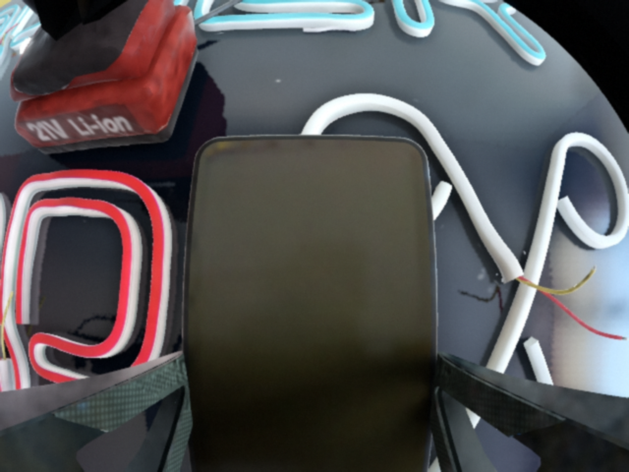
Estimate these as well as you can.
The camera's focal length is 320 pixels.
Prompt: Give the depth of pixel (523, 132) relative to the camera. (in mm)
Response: 148

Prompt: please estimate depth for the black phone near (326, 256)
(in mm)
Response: 95

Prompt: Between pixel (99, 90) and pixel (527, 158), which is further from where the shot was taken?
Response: pixel (527, 158)

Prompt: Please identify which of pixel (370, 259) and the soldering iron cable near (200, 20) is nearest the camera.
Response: pixel (370, 259)

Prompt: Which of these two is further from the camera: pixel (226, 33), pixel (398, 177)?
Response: pixel (226, 33)

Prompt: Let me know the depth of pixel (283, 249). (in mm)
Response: 95

